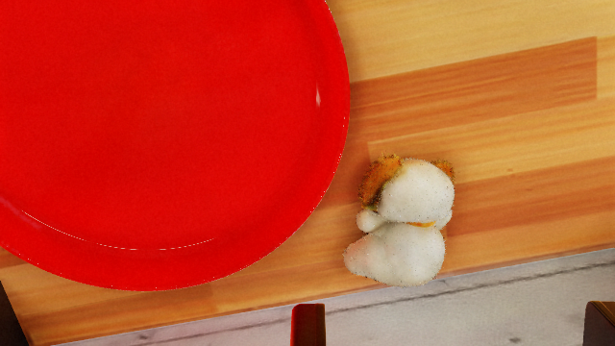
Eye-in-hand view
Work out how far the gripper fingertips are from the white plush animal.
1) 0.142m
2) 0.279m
1
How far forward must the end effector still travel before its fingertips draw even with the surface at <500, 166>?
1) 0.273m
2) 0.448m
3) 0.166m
3
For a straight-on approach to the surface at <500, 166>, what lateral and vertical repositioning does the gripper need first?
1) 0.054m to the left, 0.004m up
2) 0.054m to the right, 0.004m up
2
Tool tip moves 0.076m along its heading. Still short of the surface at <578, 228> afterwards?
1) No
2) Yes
2
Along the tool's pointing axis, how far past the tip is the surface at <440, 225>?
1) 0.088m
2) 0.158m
2
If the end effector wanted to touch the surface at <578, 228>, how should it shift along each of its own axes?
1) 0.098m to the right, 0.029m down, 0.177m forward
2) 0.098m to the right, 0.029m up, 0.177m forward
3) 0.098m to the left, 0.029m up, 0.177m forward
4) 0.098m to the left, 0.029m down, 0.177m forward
1
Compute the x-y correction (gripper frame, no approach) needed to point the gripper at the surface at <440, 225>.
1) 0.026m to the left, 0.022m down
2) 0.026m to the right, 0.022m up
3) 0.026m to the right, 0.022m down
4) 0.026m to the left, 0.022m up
3
